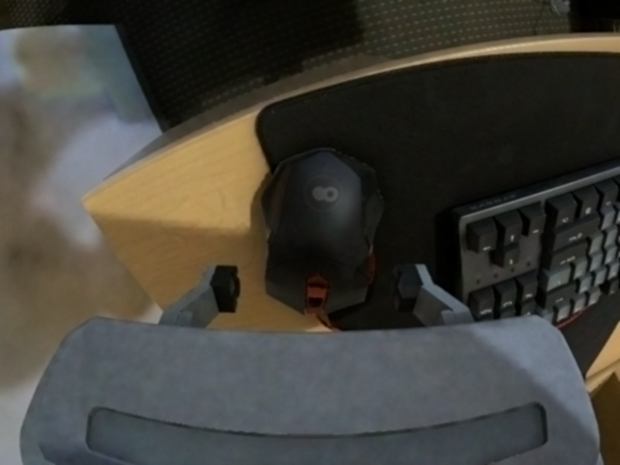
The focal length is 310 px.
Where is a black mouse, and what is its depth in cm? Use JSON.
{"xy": [330, 230], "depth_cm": 15.2}
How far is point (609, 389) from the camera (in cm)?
36.9
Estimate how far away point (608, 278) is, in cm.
18.1
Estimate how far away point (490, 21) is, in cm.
70.1
